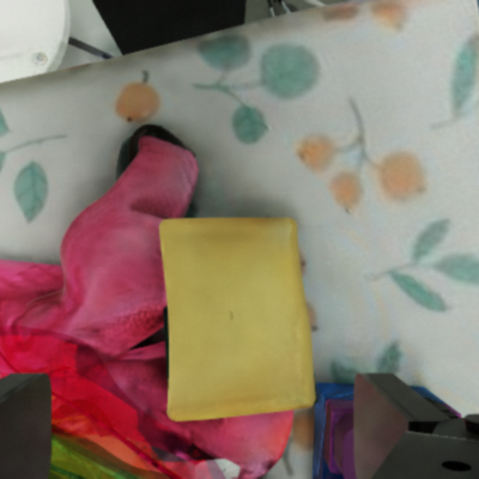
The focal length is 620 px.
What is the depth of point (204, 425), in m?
0.320
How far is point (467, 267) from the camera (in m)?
0.356
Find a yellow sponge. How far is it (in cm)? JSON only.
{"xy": [241, 272], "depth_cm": 30.4}
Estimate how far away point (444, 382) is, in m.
0.356
